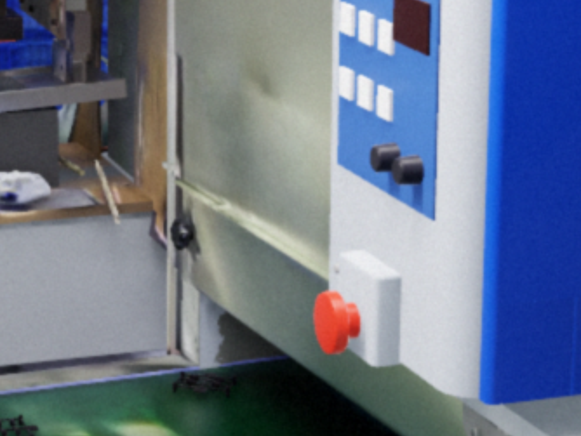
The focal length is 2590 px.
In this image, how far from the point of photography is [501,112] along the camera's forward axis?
1443 mm

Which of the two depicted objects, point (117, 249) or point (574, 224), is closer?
point (574, 224)

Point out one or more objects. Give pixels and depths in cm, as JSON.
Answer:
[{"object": "crumpled white rag", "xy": [0, 191], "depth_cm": 296.7}]

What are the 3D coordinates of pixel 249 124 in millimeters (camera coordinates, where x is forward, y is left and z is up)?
(2722, 43, 99)

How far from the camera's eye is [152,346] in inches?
121.18

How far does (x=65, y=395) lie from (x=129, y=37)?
1.661 ft

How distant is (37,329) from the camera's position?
118.87 inches

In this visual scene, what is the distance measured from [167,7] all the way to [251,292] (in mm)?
349

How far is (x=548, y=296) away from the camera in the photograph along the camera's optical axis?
1.483 m

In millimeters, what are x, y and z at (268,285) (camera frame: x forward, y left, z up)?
(2714, 23, -71)

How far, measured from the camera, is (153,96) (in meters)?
3.012

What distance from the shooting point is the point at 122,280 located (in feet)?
9.976

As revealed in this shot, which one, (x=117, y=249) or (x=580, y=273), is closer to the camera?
(x=580, y=273)

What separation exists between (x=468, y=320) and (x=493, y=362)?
0.028m

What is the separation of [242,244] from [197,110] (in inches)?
6.88

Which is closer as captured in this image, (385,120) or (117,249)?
(385,120)

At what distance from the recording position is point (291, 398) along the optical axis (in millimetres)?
2834

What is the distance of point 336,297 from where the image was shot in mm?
1561
